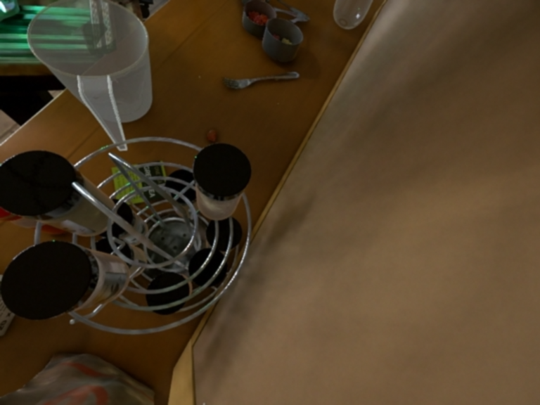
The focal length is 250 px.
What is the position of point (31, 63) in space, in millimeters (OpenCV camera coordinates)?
(-489, -284, 512)

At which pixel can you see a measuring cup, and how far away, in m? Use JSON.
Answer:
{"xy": [273, 47], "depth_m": 0.507}

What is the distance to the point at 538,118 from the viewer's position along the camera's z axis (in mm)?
66

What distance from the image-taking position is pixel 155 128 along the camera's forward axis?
432 millimetres

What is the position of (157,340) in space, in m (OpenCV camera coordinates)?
(-0.155, 0.191, 0.346)

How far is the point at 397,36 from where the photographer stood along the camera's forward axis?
279mm

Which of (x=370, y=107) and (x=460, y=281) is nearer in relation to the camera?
(x=460, y=281)

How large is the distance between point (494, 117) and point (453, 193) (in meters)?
0.029

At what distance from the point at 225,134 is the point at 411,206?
1.355 ft

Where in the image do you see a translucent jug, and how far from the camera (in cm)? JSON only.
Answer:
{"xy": [93, 59], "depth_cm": 40.3}

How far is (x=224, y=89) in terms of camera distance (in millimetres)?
489

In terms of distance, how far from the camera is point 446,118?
10.4cm

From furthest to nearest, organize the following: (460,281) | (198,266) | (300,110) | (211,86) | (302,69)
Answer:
(302,69) → (300,110) → (211,86) → (198,266) → (460,281)

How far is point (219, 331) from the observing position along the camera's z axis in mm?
244

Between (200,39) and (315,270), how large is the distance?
55.1 centimetres

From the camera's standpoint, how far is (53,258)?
5.87 inches

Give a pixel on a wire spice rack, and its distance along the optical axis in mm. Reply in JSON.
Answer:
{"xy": [169, 240], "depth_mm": 378}

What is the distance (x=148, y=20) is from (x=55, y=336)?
55.9cm

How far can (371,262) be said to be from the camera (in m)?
0.095

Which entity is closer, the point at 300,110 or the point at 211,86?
the point at 211,86
